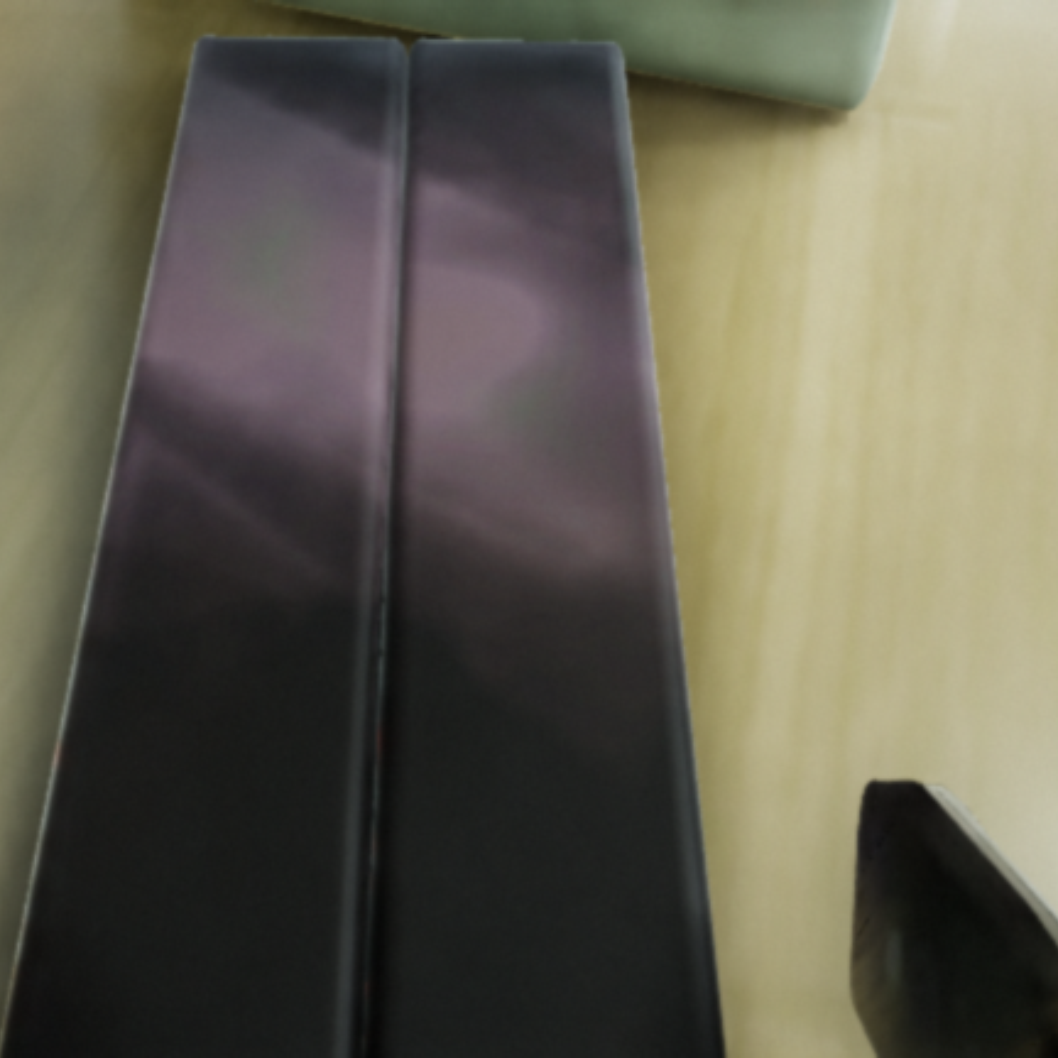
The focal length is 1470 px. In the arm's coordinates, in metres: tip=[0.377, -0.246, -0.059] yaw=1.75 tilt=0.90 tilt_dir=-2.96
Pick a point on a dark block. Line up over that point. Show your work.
Dark block: at (420, 716)
Spot straight below the gripper: (392, 877)
Offset right in the image ~ 0.004 m
Offset up in the image ~ 0.010 m
Image right, in the arm's axes = (cos(yaw), sin(yaw)) = (cos(1.75), sin(1.75)) = (-0.178, 0.984)
Image up, in the arm's axes = (-sin(yaw), cos(yaw)) = (-0.984, -0.178)
Move = offset right * image right + offset up * image up = 0.004 * (-0.178, 0.984) + 0.010 * (-0.984, -0.178) = (-0.011, 0.002) m
Target = tip + move = (0.377, -0.246) + (-0.011, 0.002) = (0.366, -0.244) m
Length of the move = sqrt((-0.011)**2 + 0.002**2) = 0.011 m
Already lined up (within 0.02 m)? 0.011 < 0.02, so yes
